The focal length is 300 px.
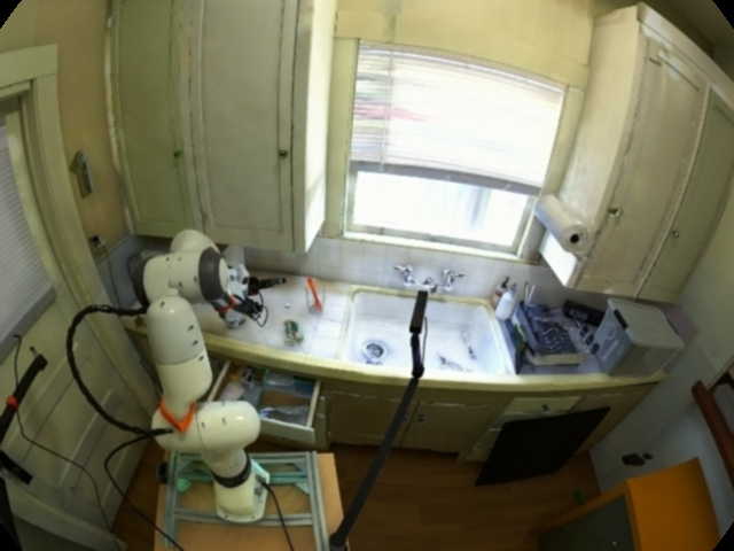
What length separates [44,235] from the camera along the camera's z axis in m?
0.718

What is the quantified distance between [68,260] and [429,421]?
1741mm

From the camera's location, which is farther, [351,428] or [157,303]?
[351,428]

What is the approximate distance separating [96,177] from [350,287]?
4.372ft

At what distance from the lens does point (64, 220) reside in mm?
729

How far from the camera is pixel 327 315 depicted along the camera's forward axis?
53.47 inches

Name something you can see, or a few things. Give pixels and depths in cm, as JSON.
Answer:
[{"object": "open drawer", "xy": [278, 427], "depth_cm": 100.8}, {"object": "cabinet door", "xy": [159, 119], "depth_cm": 85.6}, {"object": "black board", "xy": [524, 454], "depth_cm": 130.6}, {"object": "window blind", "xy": [504, 146], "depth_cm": 111.6}]

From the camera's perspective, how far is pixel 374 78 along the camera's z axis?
102.2 centimetres

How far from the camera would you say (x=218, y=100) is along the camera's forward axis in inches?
32.35

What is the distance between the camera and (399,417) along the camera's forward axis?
0.697 metres

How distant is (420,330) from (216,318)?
3.087 feet

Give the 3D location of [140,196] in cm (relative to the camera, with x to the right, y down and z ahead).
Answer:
(-99.3, -34.5, 104.7)

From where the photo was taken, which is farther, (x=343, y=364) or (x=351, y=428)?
(x=351, y=428)

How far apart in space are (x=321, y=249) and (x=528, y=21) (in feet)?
4.655

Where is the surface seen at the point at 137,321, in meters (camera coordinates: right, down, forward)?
(-1.017, 0.205, 1.069)

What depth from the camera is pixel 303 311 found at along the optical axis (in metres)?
1.358

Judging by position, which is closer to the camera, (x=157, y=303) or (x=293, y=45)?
(x=157, y=303)

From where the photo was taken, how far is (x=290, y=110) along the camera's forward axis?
2.724 feet
